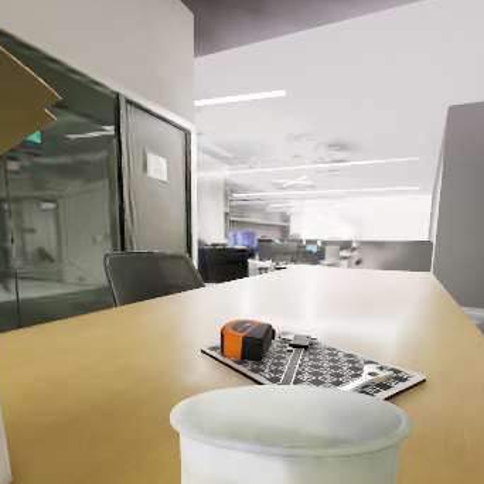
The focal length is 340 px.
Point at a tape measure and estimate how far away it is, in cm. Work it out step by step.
Position in the image: (252, 336)
Endpoints: (220, 335), (271, 343)
Apparent span = √((271 − 220)² + (343 − 335)²) = 52 px
Real span ≈ 8.6 cm
Depth = focal length × real span ÷ apparent span = 340 × 8.6 ÷ 52 = 56.2 cm
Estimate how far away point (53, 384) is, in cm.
45.0
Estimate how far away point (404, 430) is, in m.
0.10
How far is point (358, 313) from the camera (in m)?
0.91
